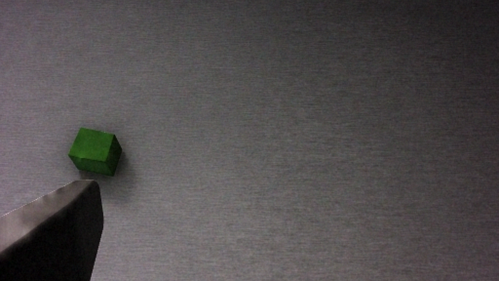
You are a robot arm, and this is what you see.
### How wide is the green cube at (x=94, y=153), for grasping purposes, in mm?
It's about 38 millimetres across.

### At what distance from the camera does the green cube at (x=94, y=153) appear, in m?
Approximately 0.422 metres.

